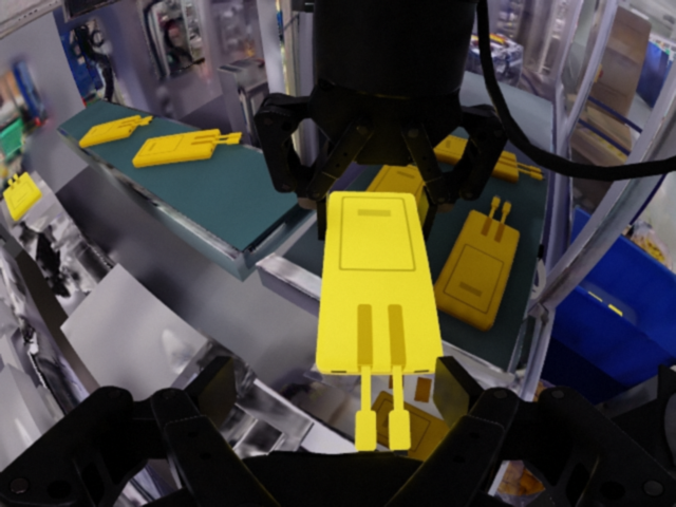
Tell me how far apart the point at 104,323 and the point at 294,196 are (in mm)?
263

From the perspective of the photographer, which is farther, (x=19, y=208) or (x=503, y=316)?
(x=19, y=208)

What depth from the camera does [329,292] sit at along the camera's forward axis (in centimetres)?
18.3

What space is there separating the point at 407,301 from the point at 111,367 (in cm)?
26.5

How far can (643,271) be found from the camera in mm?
738

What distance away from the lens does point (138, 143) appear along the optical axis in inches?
19.36

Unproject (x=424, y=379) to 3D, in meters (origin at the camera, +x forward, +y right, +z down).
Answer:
(0.440, 0.129, 0.189)

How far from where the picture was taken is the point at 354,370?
0.157 m

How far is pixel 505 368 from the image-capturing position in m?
0.254

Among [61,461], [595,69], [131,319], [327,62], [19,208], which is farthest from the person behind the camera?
[595,69]

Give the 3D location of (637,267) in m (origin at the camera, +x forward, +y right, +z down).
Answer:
(0.752, 1.029, 0.049)

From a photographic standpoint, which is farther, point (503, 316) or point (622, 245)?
point (622, 245)

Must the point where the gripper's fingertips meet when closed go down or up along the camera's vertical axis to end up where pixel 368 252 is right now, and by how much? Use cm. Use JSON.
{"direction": "up", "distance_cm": 5.3}

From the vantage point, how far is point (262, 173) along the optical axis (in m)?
0.414

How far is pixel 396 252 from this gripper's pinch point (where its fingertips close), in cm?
9.2

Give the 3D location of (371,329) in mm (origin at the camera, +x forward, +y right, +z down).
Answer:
(167, 18, 40)

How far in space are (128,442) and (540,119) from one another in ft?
2.652

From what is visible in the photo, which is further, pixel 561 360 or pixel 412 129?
pixel 561 360

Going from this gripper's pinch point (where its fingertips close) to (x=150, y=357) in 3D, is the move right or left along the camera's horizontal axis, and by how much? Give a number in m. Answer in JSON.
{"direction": "left", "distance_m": 0.165}

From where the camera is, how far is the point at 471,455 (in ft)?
0.165

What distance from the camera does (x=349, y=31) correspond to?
103 millimetres

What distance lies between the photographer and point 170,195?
15.39 inches

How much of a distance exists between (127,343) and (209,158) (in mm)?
300

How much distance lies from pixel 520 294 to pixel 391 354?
223 millimetres

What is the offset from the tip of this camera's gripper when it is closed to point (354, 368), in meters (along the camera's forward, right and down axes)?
(0.017, 0.010, 0.006)

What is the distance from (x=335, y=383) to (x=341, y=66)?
1.363 feet

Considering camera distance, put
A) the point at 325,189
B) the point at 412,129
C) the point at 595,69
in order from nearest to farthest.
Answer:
the point at 412,129 → the point at 325,189 → the point at 595,69
